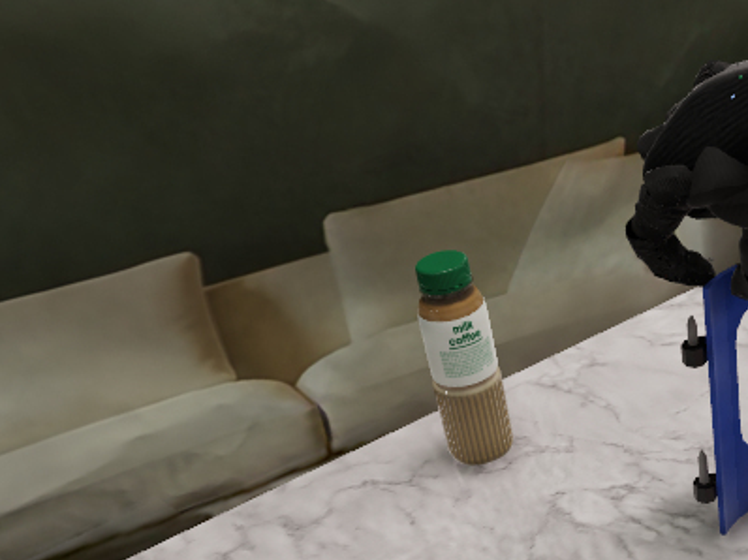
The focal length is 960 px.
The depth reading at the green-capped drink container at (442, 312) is seventy centimetres.
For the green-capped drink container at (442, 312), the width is five centimetres.
